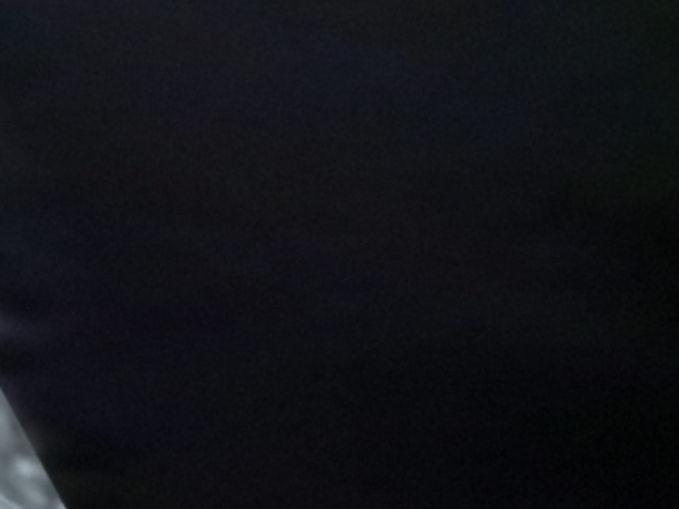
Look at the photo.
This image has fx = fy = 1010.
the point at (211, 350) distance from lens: 9.2 cm
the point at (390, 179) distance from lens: 8.2 cm
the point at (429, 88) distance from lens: 7.7 cm
